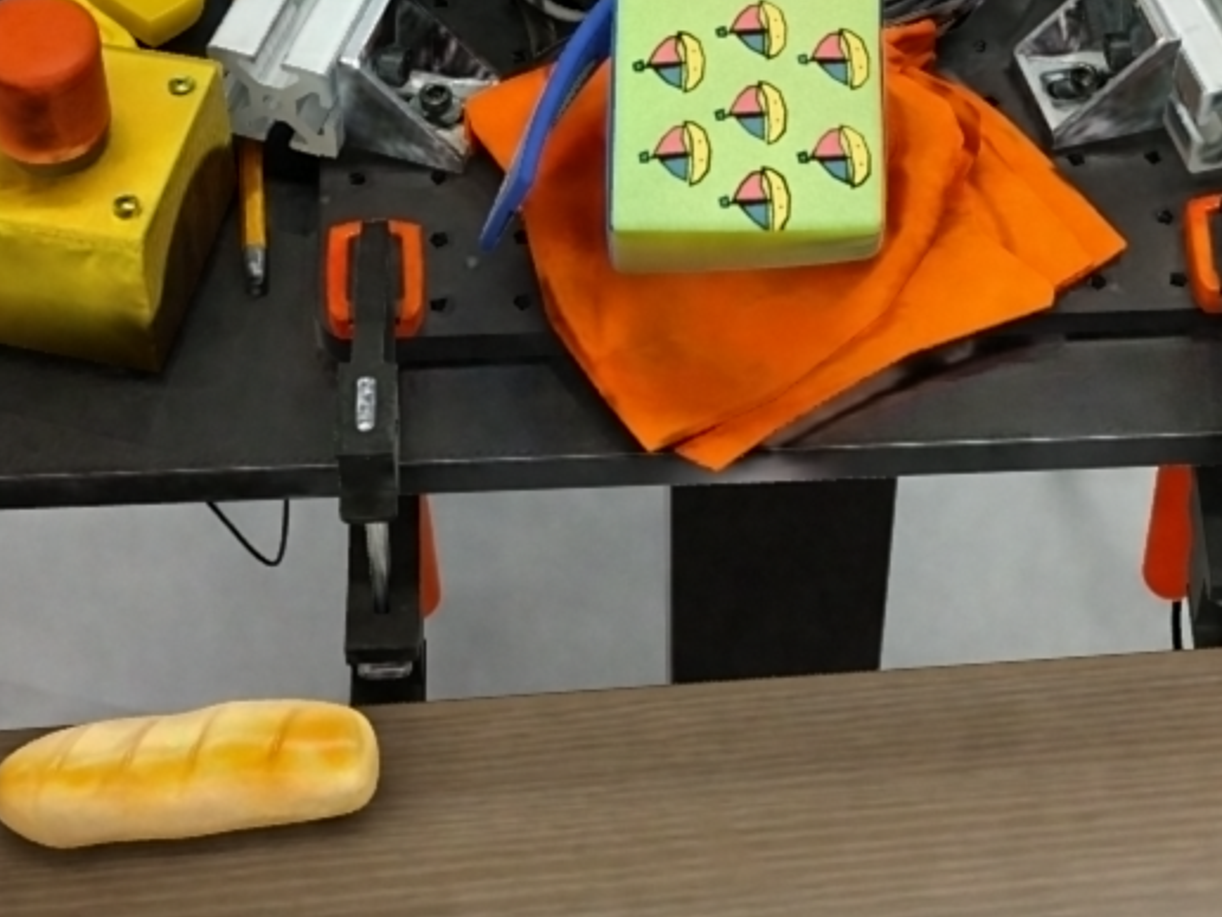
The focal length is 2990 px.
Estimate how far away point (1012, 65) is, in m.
0.990
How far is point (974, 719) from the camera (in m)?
0.845
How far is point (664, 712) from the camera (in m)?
0.838
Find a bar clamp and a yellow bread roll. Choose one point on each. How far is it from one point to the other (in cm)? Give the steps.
Bar clamp: at (1211, 515), depth: about 93.2 cm
Yellow bread roll: at (226, 742), depth: about 79.2 cm
Difference in the image plane: about 27.5 cm
Depth difference = 93.2 - 79.2 = 14.0 cm
Distance = sqrt(difference in the image plane^2 + depth difference^2) = sqrt(27.5^2 + 14.0^2) = 30.9 cm
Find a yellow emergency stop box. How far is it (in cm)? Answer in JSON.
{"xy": [46, 223], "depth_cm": 86.2}
